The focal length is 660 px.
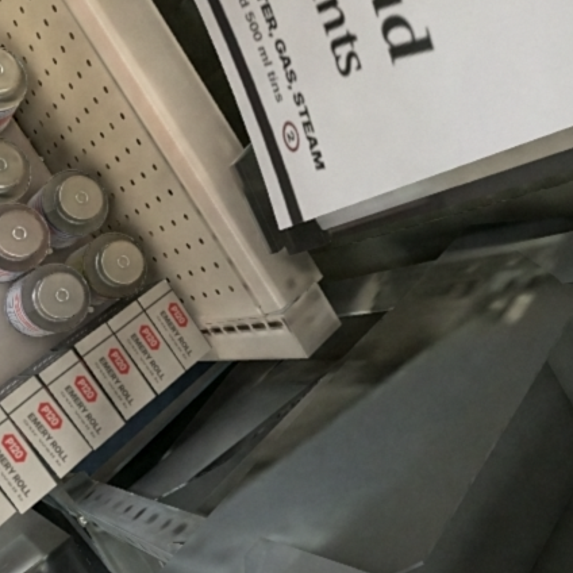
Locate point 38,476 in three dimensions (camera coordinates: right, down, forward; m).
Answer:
(-0.219, 0.167, 0.568)

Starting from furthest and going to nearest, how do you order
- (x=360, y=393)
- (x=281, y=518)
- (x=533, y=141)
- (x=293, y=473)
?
(x=360, y=393)
(x=293, y=473)
(x=281, y=518)
(x=533, y=141)

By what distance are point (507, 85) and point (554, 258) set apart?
17.6 centimetres

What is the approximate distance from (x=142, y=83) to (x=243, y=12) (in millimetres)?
99

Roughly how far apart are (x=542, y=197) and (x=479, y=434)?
234 millimetres

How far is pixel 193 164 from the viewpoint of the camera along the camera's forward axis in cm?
53.7

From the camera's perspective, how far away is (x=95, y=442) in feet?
1.969

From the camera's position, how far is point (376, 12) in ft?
1.311

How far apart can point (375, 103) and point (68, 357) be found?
360 mm

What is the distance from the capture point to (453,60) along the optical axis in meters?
0.370

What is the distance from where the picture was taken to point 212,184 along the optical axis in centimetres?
54.4

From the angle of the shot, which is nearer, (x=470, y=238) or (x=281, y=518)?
(x=281, y=518)

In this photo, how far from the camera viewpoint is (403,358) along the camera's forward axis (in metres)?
0.470

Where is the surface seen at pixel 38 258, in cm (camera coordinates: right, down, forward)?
(-23.3, -2.6, 60.1)

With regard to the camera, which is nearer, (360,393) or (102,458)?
(360,393)

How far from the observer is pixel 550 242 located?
19.70 inches

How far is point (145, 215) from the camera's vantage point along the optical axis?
628 mm
